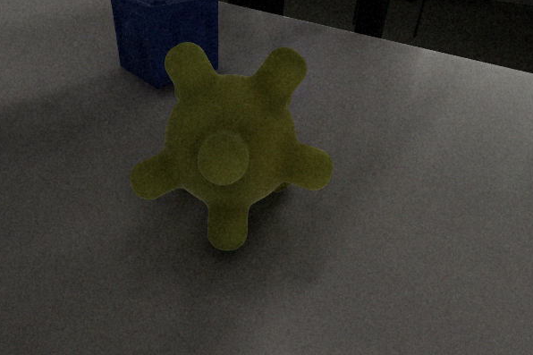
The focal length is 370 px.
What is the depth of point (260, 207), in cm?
15.3
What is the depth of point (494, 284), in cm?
12.4
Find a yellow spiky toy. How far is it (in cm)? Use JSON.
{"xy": [230, 122], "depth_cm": 11.4}
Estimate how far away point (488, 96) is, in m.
0.249
